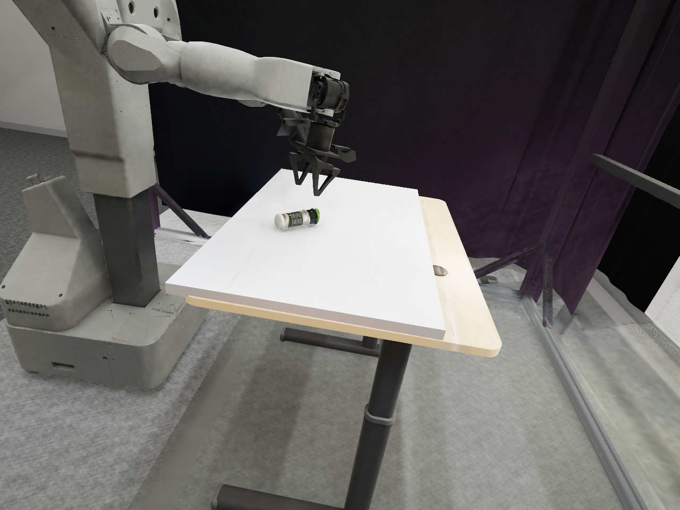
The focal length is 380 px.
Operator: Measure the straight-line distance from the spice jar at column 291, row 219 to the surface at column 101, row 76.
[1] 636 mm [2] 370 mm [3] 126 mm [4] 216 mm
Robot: [1]
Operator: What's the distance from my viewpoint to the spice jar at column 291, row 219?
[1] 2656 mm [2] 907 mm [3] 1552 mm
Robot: [2]
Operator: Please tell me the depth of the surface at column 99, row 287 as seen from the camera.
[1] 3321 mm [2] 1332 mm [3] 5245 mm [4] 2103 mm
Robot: [2]
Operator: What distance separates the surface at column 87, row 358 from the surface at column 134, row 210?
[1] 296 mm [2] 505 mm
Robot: [2]
